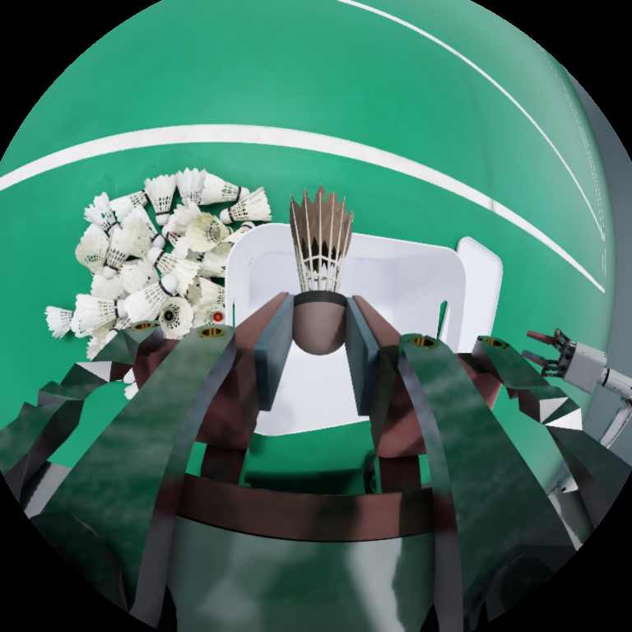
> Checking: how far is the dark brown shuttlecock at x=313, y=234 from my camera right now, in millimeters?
109 mm
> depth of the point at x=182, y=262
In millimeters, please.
306 mm
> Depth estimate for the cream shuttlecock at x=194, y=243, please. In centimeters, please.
32.5 cm
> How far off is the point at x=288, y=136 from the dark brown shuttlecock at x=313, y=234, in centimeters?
42.0 cm
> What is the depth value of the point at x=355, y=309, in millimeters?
88 mm
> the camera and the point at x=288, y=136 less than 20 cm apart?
No
